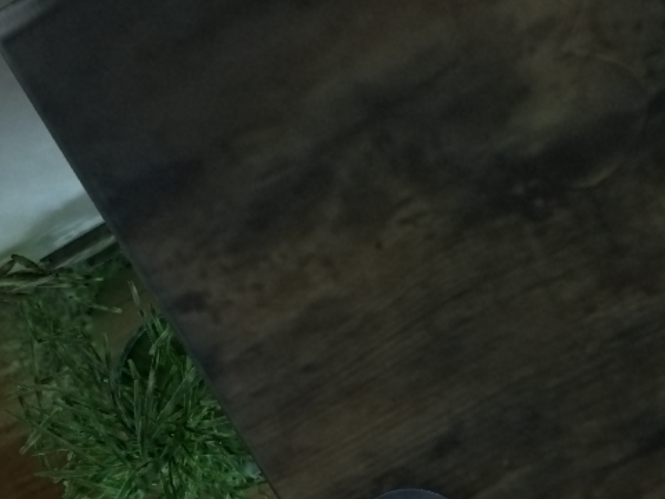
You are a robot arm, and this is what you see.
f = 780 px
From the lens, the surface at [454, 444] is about 24.3 cm away.
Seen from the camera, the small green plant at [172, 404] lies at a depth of 59.8 cm.
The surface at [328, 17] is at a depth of 23.4 cm.
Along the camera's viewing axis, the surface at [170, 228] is 24.4 cm out.
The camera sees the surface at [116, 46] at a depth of 24.0 cm.
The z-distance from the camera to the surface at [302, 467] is 24.9 cm.
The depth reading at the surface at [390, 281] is 24.0 cm.
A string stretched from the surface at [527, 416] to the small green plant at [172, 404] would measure 40.8 cm.
